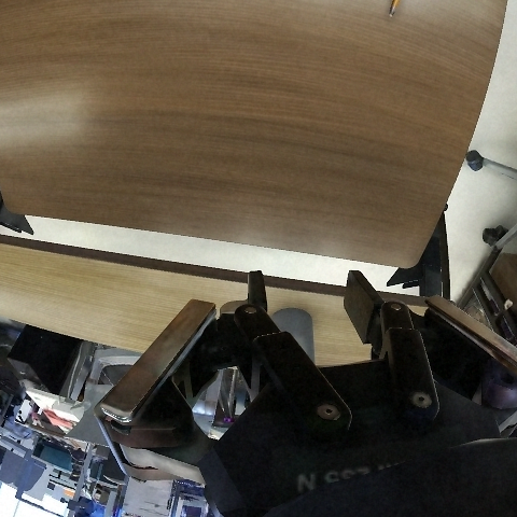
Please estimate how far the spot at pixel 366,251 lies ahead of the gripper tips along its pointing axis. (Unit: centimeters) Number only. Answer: 23.4
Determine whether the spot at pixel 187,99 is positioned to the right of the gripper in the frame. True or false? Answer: false
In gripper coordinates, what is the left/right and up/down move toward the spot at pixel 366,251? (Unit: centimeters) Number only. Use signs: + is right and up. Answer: (13.4, -6.7)
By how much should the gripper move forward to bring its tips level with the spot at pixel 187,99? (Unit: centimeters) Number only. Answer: 20.3
